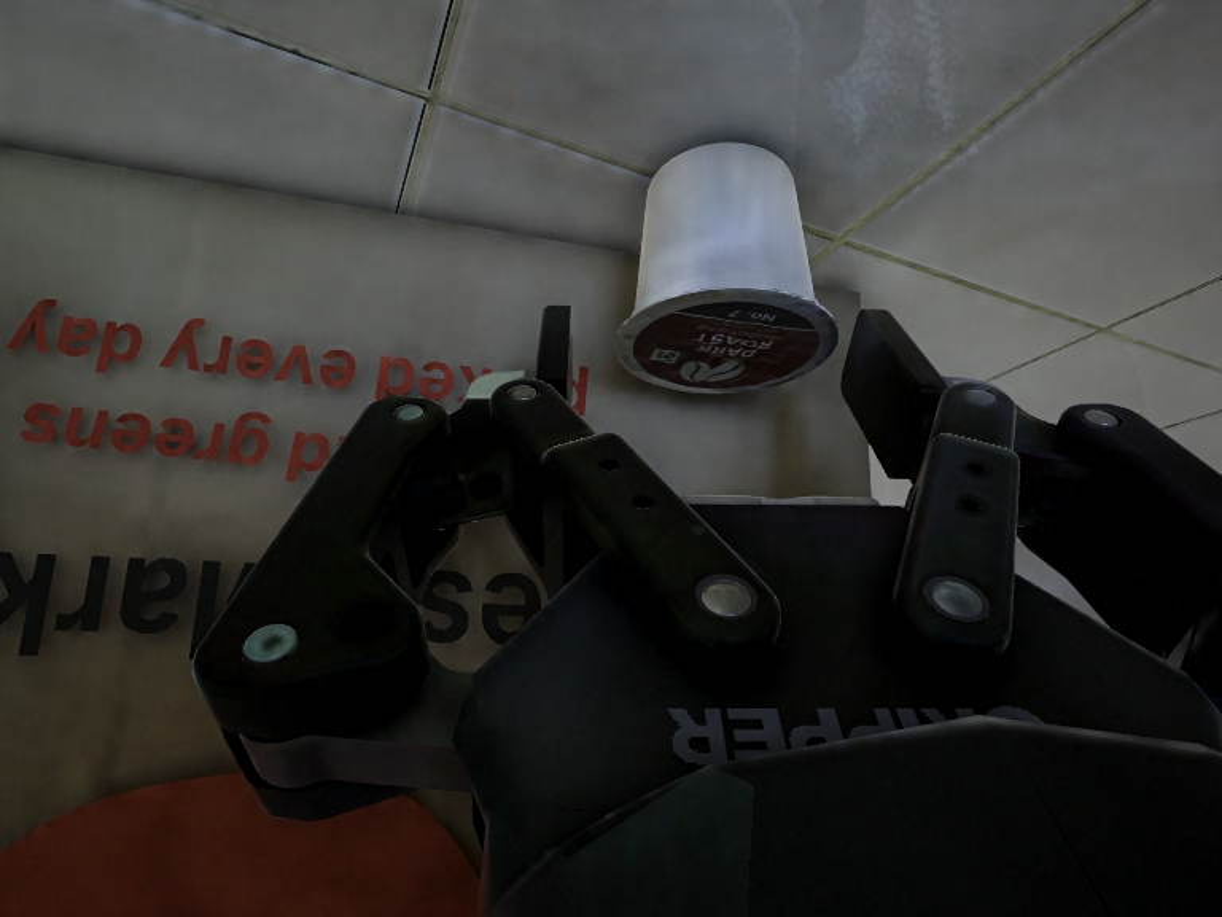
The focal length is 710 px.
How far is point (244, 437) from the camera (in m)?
0.168
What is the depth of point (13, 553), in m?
0.151
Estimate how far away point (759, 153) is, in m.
0.160
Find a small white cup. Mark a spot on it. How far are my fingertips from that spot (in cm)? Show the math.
Where the fingertips would meet: at (706, 334), depth ≈ 17.0 cm
Small white cup: at (696, 279), depth ≈ 14.6 cm
Ahead = object depth - fingertip depth = 14.6 - 17.0 = -2.4 cm
Right of the fingertips ≈ -0.5 cm
Down from the fingertips ≈ -0.7 cm
Total distance = sqrt(ahead^2 + right^2 + down^2) = sqrt((-2.4)^2 + (-0.5)^2 + (-0.7)^2) = 2.5 cm
